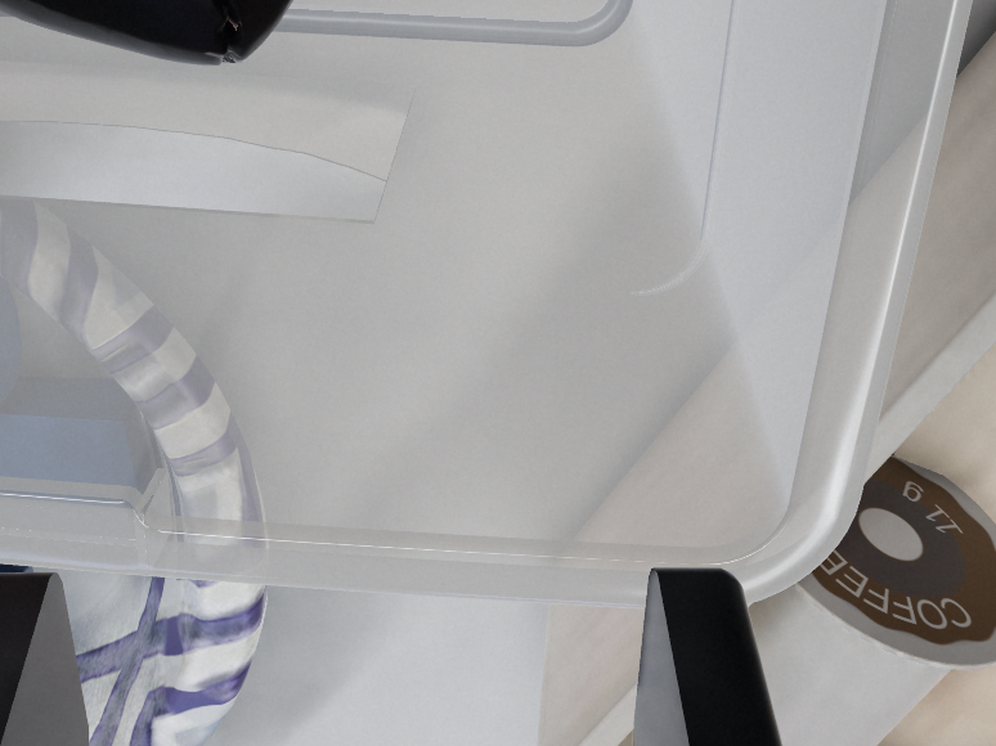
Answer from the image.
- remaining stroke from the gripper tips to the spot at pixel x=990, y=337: 65mm.
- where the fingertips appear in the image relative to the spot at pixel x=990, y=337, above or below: Below.
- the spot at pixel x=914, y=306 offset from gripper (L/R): Right by 70mm.
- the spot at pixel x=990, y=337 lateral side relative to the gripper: Right.
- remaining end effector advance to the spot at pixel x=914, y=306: 81mm.
